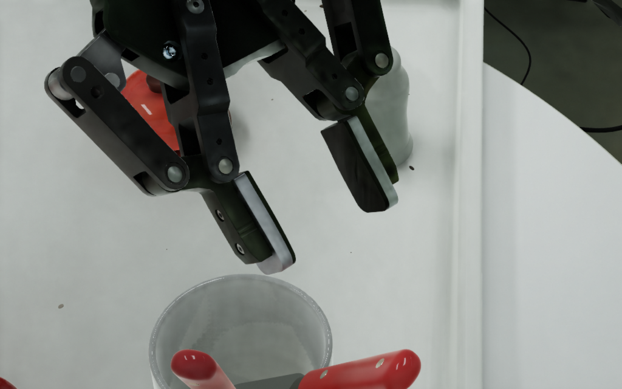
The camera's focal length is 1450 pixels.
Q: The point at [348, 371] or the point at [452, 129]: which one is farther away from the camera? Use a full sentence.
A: Ranking the point at [348, 371] and the point at [452, 129] by depth, the farther comes out as the point at [452, 129].
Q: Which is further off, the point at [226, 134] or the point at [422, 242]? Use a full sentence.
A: Between the point at [422, 242] and the point at [226, 134], the one that lies farther from the camera is the point at [422, 242].
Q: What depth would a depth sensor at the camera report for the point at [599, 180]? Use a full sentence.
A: The point at [599, 180] appears at a camera distance of 841 mm.
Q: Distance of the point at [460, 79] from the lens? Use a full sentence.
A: In camera coordinates, the point at [460, 79] has a depth of 867 mm.
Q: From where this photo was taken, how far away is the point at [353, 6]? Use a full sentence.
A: Looking through the camera, the point at [353, 6] is about 545 mm away.
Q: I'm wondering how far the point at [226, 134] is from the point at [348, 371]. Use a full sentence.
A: A straight line from the point at [348, 371] to the point at [226, 134] would be 110 mm long.
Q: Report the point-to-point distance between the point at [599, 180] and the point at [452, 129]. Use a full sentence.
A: The segment joining the point at [599, 180] and the point at [452, 129] has a length of 91 mm.
